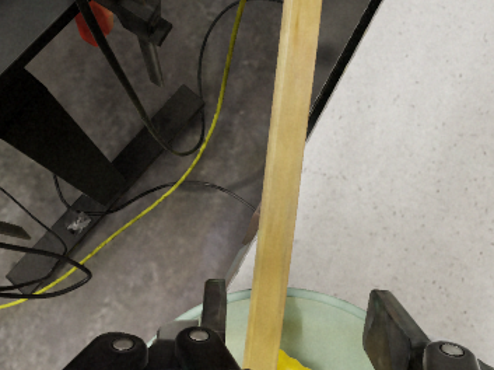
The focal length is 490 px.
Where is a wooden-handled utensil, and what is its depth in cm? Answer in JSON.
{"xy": [305, 2], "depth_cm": 16.9}
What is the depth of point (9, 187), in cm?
120.9
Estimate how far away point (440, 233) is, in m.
0.317
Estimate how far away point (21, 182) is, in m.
1.210
